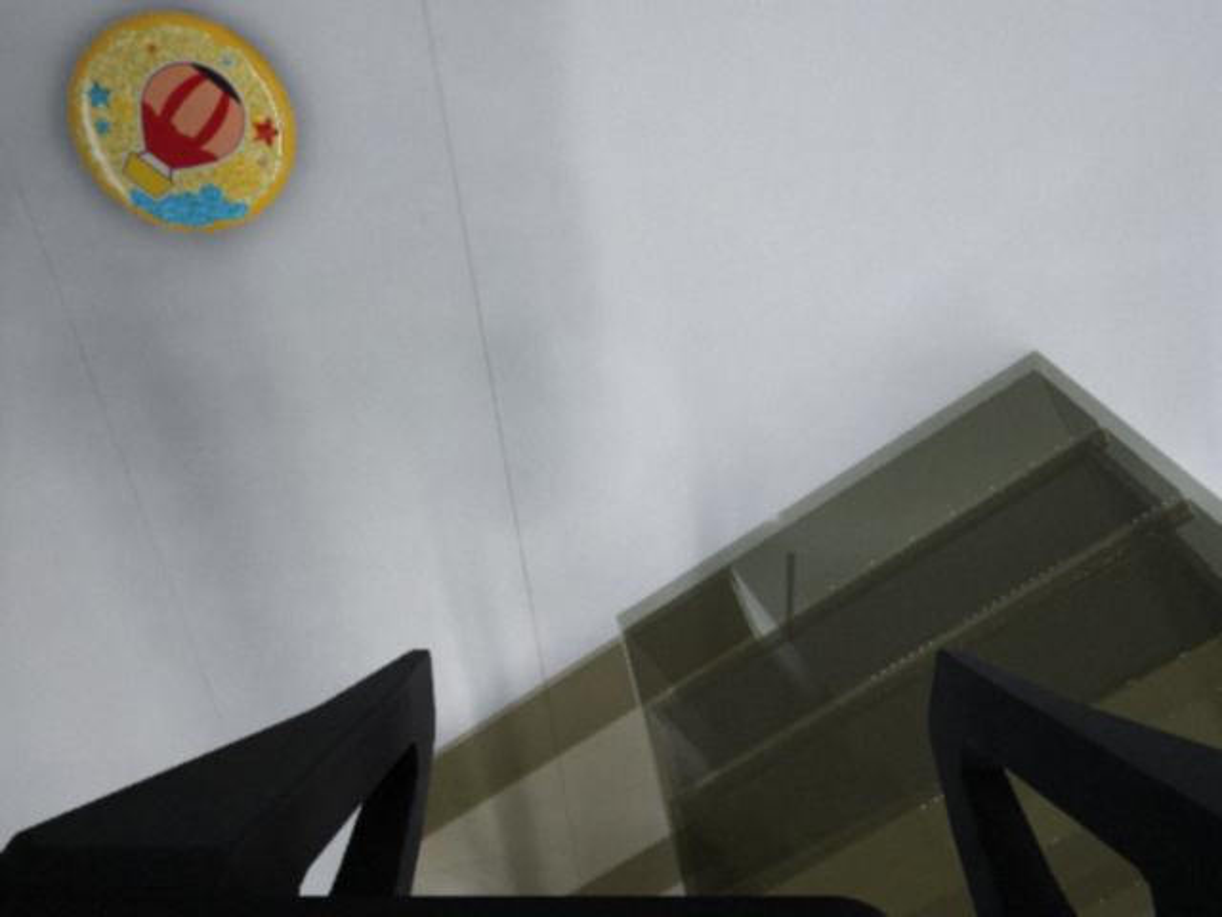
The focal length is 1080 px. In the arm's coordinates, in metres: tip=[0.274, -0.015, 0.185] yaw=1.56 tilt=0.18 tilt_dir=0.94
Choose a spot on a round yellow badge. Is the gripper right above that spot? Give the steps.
Round yellow badge: pixel (170, 86)
Spot straight below the gripper: (581, 363)
Offset right in the image ~ -0.081 m
Offset up in the image ~ 0.068 m
Image right, in the arm's axes = (cos(yaw), sin(yaw)) = (cos(1.56), sin(1.56)) = (0.011, 1.000)
Image up, in the arm's axes = (-sin(yaw), cos(yaw)) = (-1.000, 0.011)
Move = offset right * image right + offset up * image up = -0.081 * (0.011, 1.000) + 0.068 * (-1.000, 0.011) = (-0.069, -0.080) m
Target = tip + move = (0.274, -0.015) + (-0.069, -0.080) = (0.205, -0.095) m
Distance to move = sqrt((-0.069)**2 + (-0.080)**2) = 0.106 m
Lined up (within 0.02 m)? 0.106 >= 0.02, so no
